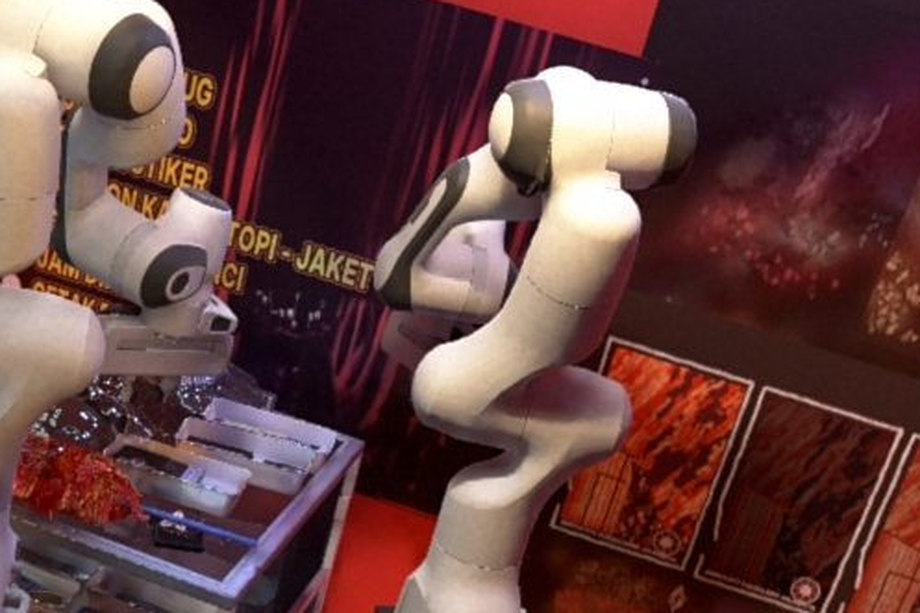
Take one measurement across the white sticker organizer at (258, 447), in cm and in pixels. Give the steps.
True span ≈ 19.3 cm
Edge pixels: (176, 438), (306, 474)
Span in the image = √((306 - 176)² + (474 - 438)²) = 135 px
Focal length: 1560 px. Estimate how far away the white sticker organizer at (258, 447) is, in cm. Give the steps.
Depth = focal length × true span / span in the image = 1560 × 19.3 / 135 = 223.0 cm
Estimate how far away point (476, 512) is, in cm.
182.9
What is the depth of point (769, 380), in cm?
228.7
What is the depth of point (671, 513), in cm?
241.0
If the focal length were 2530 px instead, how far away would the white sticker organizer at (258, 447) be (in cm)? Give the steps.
Depth = focal length × true span / span in the image = 2530 × 19.3 / 135 = 361.7 cm
